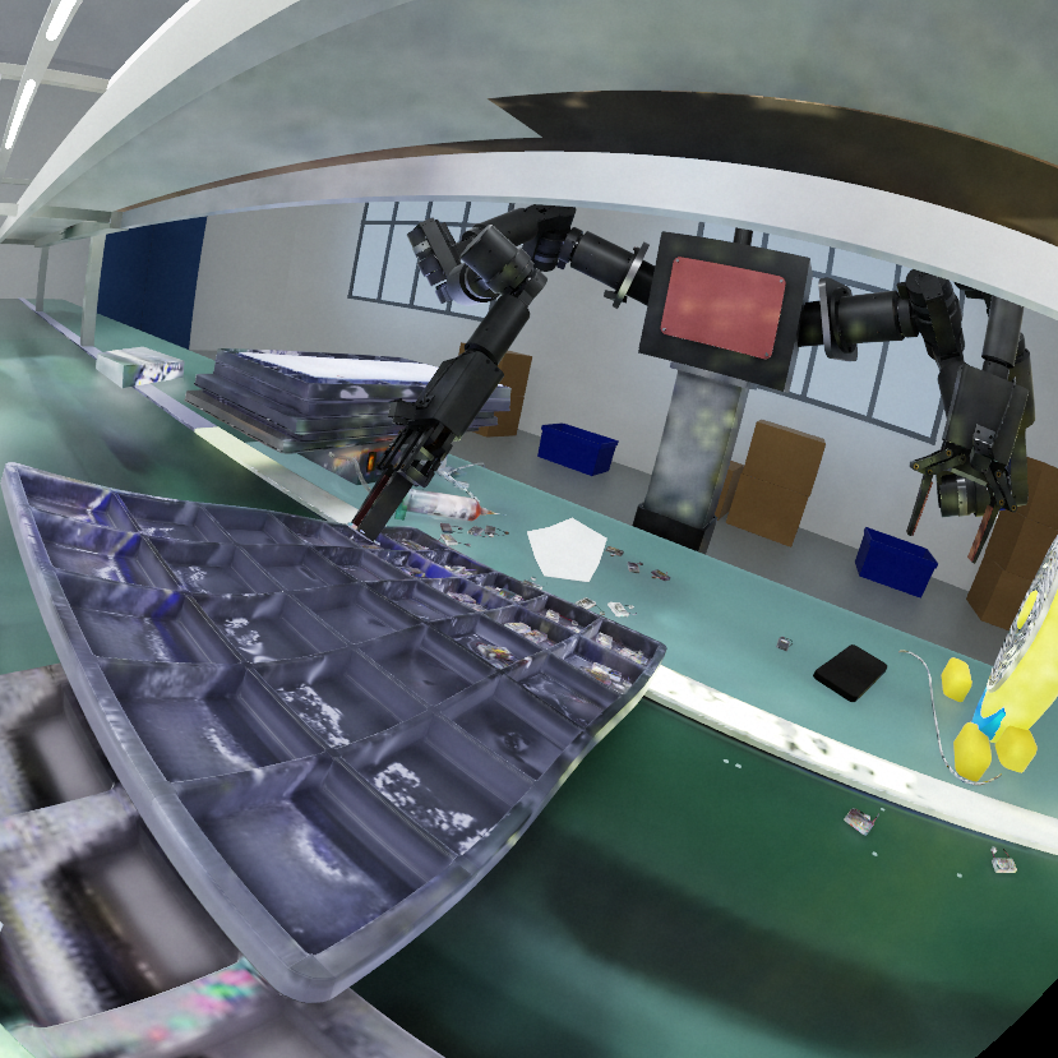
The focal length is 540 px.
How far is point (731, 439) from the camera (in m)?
1.031
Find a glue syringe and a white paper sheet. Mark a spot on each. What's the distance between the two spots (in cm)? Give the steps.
Glue syringe: pixel (420, 500), depth ≈ 87.8 cm
White paper sheet: pixel (574, 557), depth ≈ 83.9 cm
Gap in the image plane ≈ 26.2 cm
Depth gap = 87.8 - 83.9 = 3.9 cm
Distance = sqrt(gap in the image plane^2 + depth gap^2) = sqrt(26.2^2 + 3.9^2) = 26.5 cm
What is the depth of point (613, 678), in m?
0.445
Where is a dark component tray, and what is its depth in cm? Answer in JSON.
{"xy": [220, 625], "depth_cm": 30.4}
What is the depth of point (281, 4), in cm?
18.2
